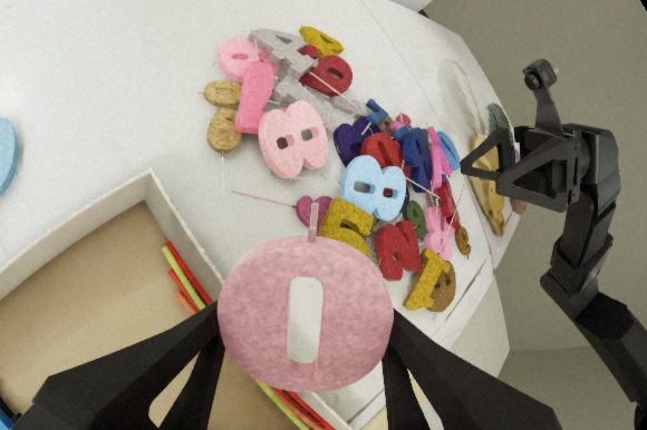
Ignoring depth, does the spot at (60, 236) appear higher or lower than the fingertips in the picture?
higher
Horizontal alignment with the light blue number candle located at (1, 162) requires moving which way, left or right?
left
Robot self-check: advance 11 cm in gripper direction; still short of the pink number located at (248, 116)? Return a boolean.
true
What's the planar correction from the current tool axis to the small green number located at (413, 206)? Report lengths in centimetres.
right: 12.3 cm, down: 3.9 cm
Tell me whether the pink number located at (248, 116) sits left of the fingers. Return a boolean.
true
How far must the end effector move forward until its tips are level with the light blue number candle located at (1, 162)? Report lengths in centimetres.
2.7 cm
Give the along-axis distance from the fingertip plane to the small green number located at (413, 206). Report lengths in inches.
8.8 in
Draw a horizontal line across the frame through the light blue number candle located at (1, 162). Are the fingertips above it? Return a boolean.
false
